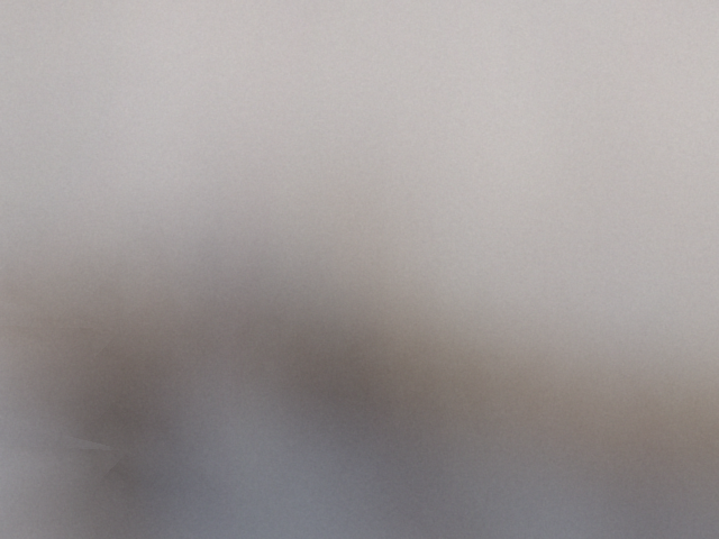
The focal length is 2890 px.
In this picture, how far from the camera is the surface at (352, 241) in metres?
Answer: ~1.93 meters
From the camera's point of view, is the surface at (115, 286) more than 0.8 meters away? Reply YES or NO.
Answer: YES
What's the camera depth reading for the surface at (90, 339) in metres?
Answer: ~2.04 meters
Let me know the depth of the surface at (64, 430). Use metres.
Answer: ~2.08 meters
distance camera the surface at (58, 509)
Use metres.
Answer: ~2.11 meters
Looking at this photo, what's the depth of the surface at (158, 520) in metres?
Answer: ~2.08 meters
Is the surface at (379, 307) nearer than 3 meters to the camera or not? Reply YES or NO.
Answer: YES
